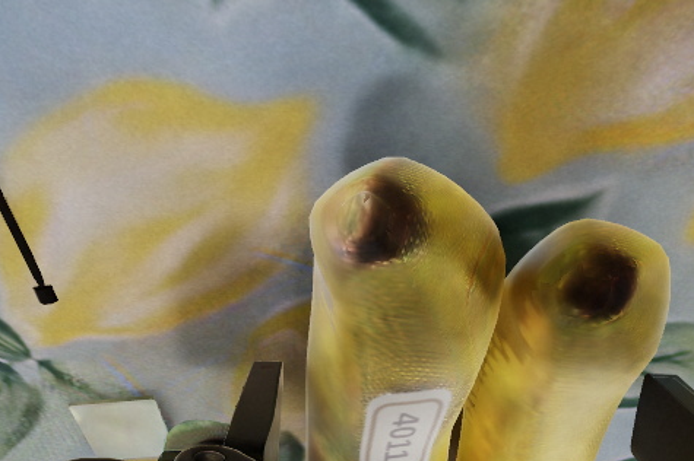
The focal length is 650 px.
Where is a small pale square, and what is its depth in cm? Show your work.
Pixel: (121, 416)
Endpoints: (82, 431), (166, 424)
Span in pixels = √((166 - 82)² + (431 - 424)²) = 84 px
True span ≈ 2.4 cm
Depth = focal length × true span / span in pixels = 650 × 2.4 / 84 = 18.6 cm
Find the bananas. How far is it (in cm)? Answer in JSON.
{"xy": [422, 285], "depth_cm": 8.7}
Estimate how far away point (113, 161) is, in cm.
13.5
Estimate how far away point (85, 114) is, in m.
0.129
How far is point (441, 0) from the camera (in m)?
0.109
